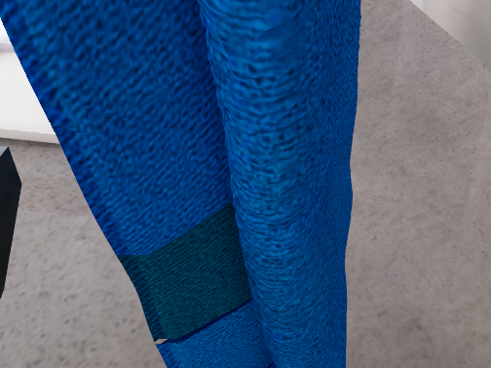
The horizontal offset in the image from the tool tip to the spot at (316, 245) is 0.4 cm right.
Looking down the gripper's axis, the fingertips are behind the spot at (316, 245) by 5.1 cm.
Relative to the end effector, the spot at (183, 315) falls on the left.
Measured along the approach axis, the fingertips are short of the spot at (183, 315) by 5.0 cm.
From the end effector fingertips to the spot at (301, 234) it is 7.8 cm.
